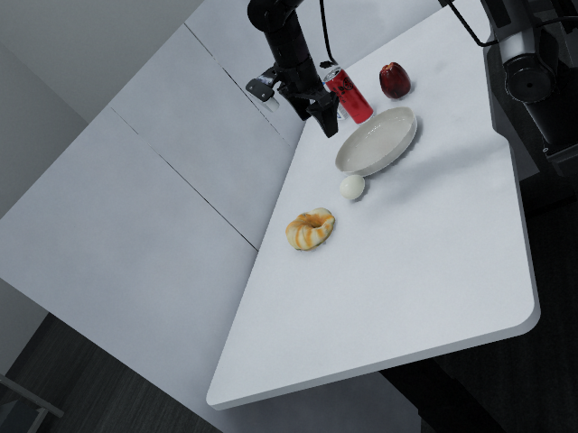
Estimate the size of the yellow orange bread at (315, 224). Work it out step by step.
Real size ≈ 10.7 cm
Edge pixels: (291, 246), (330, 212)
Size in the image = sqrt((330 - 291)^2 + (246 - 212)^2) = 52 px
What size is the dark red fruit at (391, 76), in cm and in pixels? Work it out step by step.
Real size ≈ 8.6 cm
Edge pixels: (386, 65), (402, 96)
Size in the image = sqrt((402 - 386)^2 + (96 - 65)^2) = 35 px
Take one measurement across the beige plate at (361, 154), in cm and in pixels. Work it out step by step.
Real size ≈ 20.8 cm
Edge pixels: (339, 171), (415, 114)
Size in the image = sqrt((415 - 339)^2 + (171 - 114)^2) = 95 px
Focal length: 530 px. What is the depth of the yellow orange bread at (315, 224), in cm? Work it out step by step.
Depth = focal length * real size / size in the image = 530 * 10.7 / 52 = 109.1 cm
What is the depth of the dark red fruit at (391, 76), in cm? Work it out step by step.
Depth = focal length * real size / size in the image = 530 * 8.6 / 35 = 130.2 cm
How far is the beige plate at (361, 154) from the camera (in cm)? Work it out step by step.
Depth = focal length * real size / size in the image = 530 * 20.8 / 95 = 116.0 cm
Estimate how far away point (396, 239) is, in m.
0.913
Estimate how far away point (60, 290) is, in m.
0.813
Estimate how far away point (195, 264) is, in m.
1.053
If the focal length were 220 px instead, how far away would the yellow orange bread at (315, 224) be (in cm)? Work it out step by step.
Depth = focal length * real size / size in the image = 220 * 10.7 / 52 = 45.3 cm
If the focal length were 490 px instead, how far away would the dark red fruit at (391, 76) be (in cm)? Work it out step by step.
Depth = focal length * real size / size in the image = 490 * 8.6 / 35 = 120.4 cm
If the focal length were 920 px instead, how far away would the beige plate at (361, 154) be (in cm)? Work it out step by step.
Depth = focal length * real size / size in the image = 920 * 20.8 / 95 = 201.4 cm
